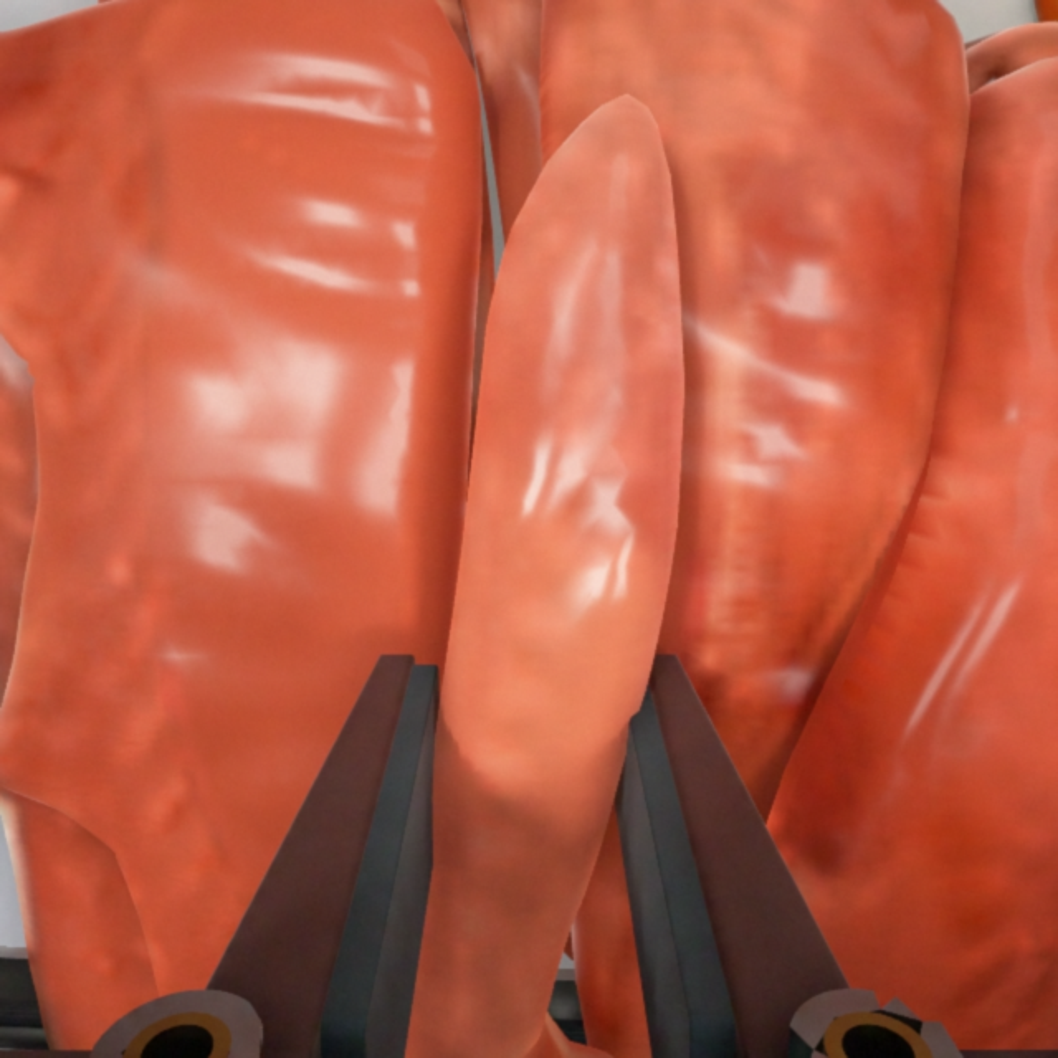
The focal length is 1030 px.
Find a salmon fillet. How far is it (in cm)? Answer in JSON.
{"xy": [523, 633], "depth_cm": 10.6}
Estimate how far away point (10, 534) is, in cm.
15.5
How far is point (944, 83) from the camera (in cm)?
12.2
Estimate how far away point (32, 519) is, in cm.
15.4
